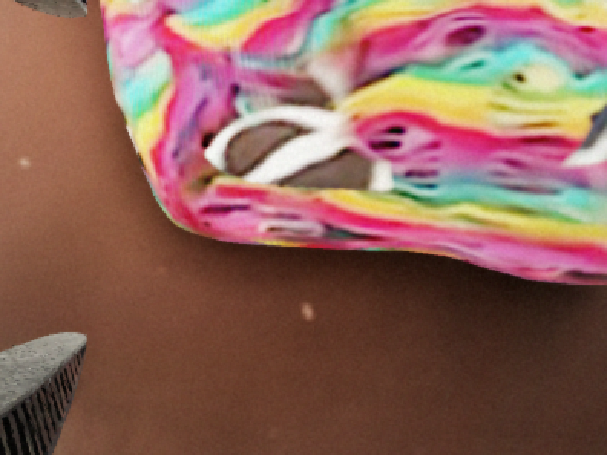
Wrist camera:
A string stretched from the surface at column 23, row 301 to the surface at column 405, row 141 would measure 8.1 inches.
The surface at column 147, row 377 lies at roughly 11.2 inches from the camera.
The surface at column 23, row 301 and the surface at column 491, row 448 differ in depth, and the closer of them is the surface at column 491, row 448.
Along the camera's viewing axis, the surface at column 434, row 31 is 8.3 inches out.
The surface at column 405, row 141 is at a depth of 8.7 inches.
From the surface at column 373, row 346 to the surface at column 140, row 181 it is 5.6 inches.
Relative to the camera, the surface at column 373, row 346 sits at a depth of 10.6 inches.
The distance from the camera to the surface at column 140, row 181 is 12.1 inches.
